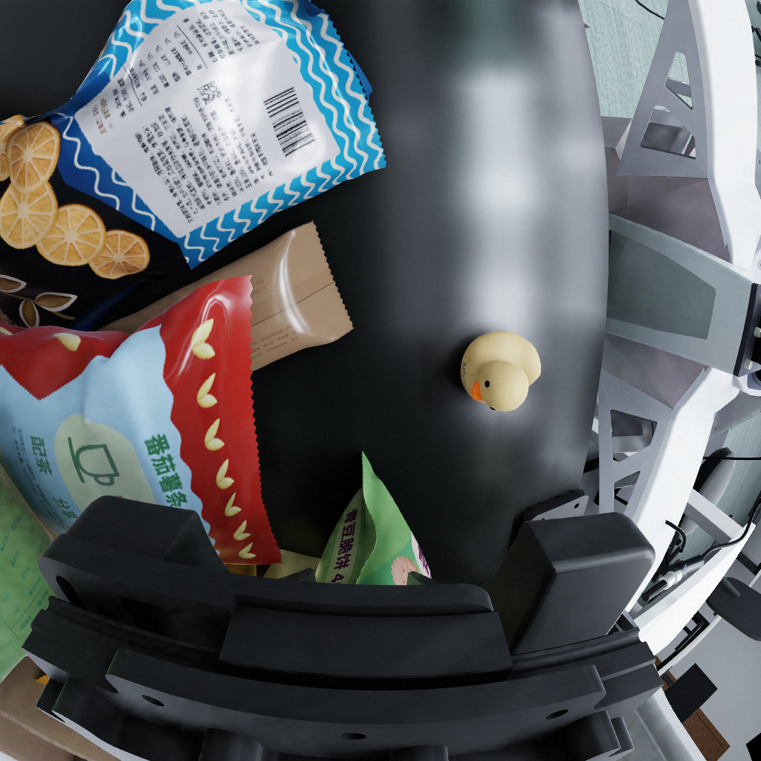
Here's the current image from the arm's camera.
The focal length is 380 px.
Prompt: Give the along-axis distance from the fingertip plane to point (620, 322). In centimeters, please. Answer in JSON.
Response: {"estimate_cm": 26.6}

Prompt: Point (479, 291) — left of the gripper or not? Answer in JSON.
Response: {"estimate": false}

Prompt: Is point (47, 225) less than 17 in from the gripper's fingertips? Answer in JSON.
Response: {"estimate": true}

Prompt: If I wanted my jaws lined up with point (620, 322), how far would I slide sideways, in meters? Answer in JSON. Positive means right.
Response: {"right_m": 0.291}

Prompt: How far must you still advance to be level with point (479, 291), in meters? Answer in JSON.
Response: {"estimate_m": 0.105}

